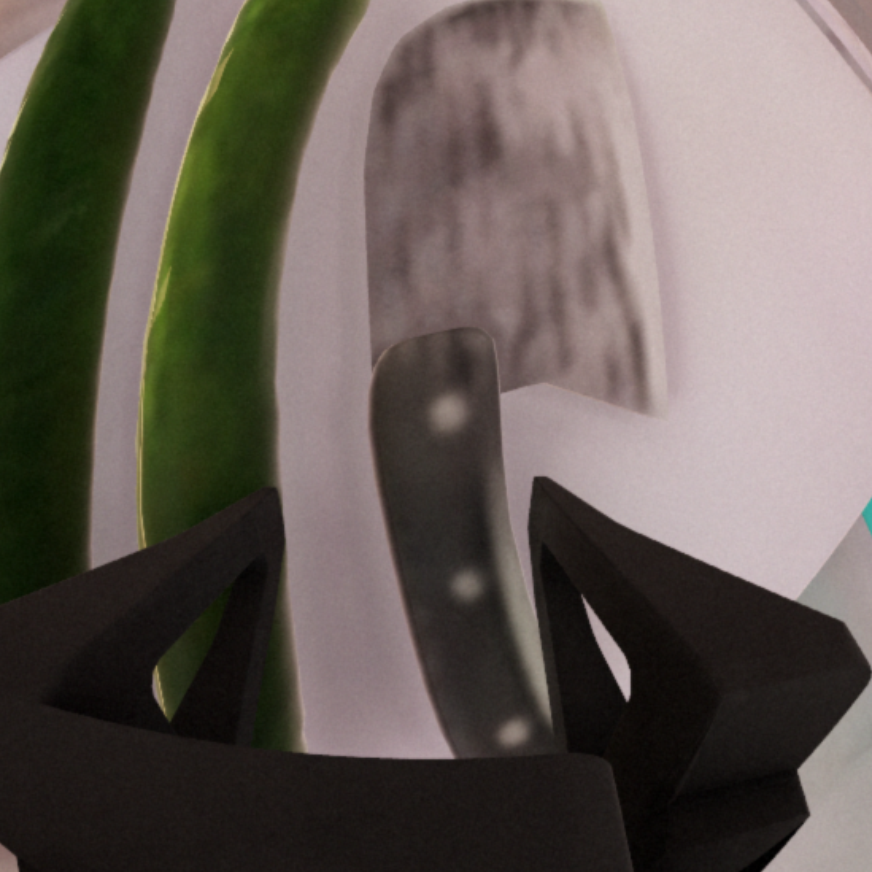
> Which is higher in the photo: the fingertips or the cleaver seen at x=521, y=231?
In the photo, the cleaver seen at x=521, y=231 appears higher than the fingertips.
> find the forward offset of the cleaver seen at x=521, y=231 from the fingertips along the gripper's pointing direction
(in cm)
Looks like 5.9 cm.
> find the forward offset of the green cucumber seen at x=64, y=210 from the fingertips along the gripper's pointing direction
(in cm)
Looks like 2.4 cm.
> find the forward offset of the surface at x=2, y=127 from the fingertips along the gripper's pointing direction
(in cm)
Looks like 6.8 cm.
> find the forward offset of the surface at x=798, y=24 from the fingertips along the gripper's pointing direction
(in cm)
Looks like 17.6 cm.
